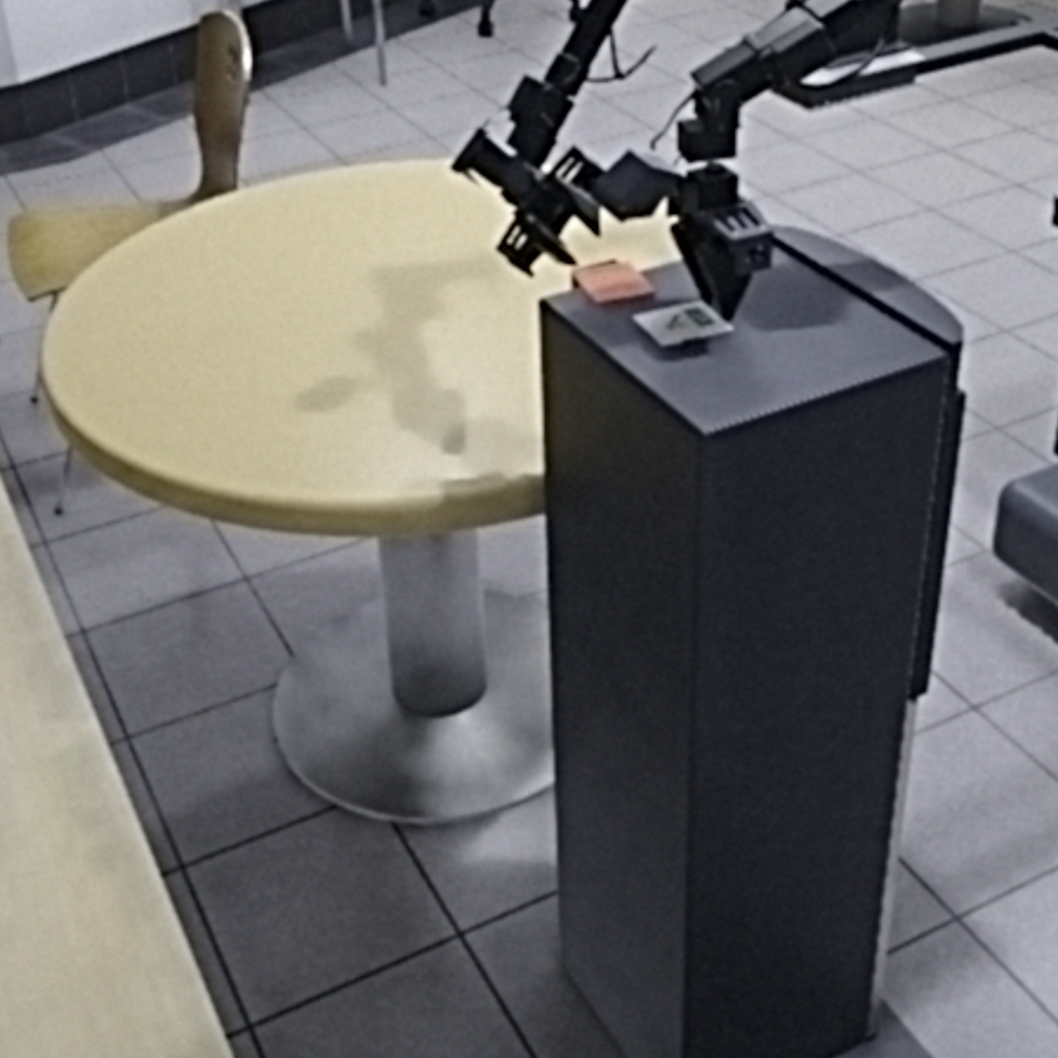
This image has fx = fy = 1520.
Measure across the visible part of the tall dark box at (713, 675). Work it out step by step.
Physical size ~ 42.4 cm
Edges: (551, 681), (932, 668)
Size in the image = sqrt((932 - 551)**2 + (681 - 668)**2) = 381 px
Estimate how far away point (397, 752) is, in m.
2.331
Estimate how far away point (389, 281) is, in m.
2.138
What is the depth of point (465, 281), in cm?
212.8
